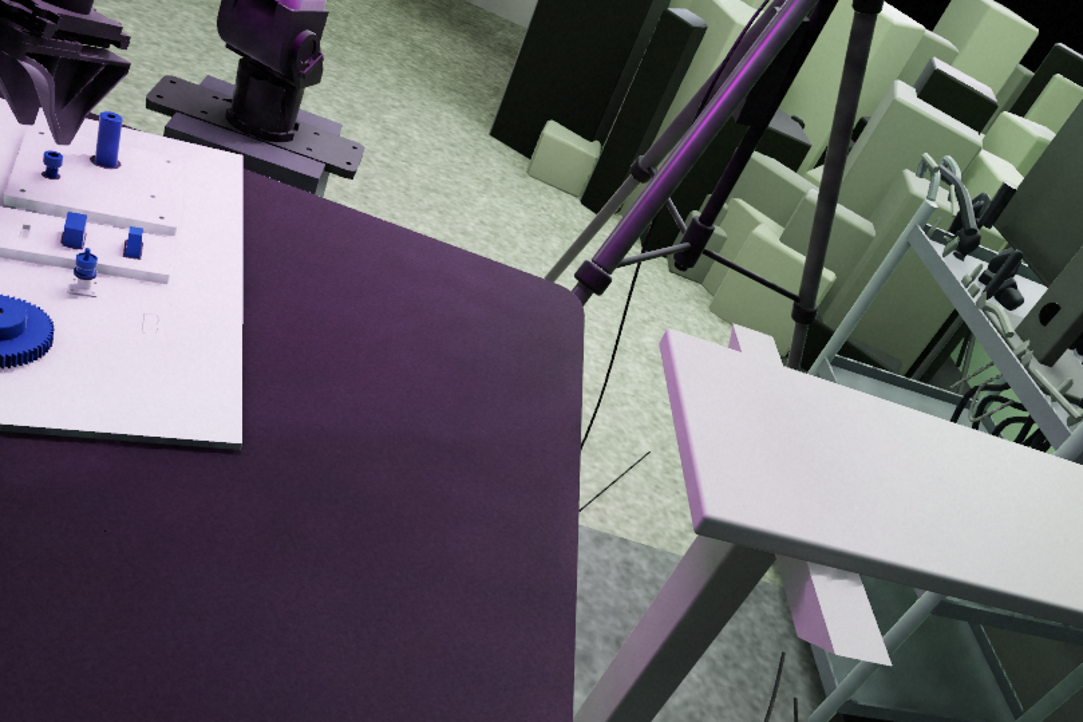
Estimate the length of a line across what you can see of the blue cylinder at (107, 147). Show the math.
Real size ≈ 4.4 cm
Edges: (105, 167), (111, 112)
Size in the image = sqrt((111 - 105)^2 + (167 - 112)^2) = 55 px
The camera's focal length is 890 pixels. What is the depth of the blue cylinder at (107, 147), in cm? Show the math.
Depth = focal length * real size / size in the image = 890 * 4.4 / 55 = 71.2 cm
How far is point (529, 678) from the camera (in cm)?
54.7
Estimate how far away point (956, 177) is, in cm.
178.2
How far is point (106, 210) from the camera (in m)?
0.680
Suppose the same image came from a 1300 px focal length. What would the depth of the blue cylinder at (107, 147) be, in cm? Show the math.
Depth = focal length * real size / size in the image = 1300 * 4.4 / 55 = 104.0 cm
